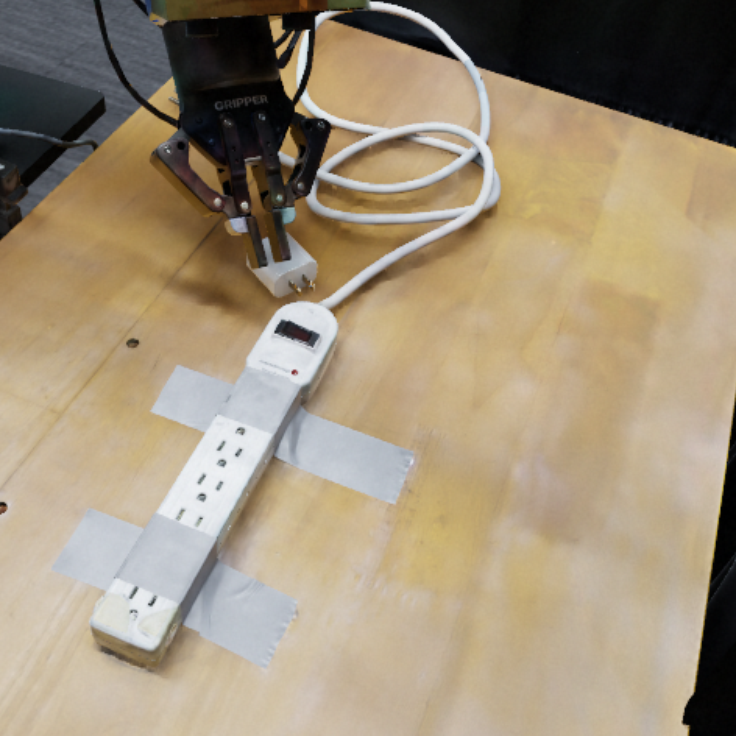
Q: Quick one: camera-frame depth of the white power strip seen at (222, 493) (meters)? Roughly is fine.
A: About 0.56 m
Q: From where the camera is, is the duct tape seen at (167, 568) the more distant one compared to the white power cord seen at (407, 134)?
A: Nope
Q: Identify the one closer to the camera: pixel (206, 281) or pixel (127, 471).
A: Pixel (127, 471)
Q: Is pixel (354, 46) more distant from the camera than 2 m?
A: Nope
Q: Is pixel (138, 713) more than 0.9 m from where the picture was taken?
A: Nope
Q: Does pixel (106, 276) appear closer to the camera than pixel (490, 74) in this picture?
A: Yep
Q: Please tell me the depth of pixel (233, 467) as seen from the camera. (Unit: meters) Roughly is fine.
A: About 0.57 m
